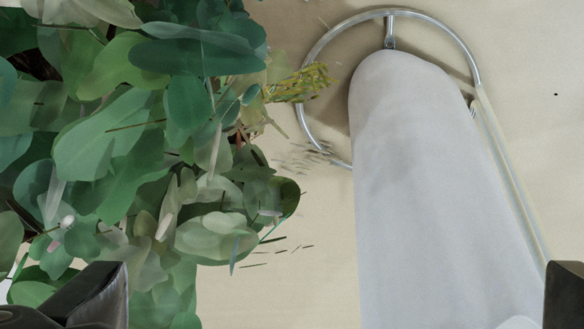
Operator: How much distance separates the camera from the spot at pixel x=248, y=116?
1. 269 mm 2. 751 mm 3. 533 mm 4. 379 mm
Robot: 4.
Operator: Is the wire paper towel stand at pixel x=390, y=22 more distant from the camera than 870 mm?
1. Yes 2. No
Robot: 2.
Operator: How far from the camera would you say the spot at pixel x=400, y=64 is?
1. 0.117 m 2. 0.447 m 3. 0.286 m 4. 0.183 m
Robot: 2.
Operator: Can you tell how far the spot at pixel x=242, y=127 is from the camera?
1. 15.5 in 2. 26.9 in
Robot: 1.
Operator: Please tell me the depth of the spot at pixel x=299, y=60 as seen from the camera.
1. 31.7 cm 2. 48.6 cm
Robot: 2.
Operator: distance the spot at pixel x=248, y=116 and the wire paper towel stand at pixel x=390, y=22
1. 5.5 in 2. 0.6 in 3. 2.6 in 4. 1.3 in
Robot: 1.
